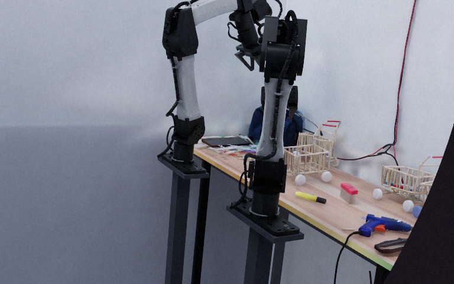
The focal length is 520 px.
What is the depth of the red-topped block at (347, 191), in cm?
144.4
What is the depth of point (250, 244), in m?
1.231
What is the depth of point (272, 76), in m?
1.108
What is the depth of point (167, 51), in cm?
147.4
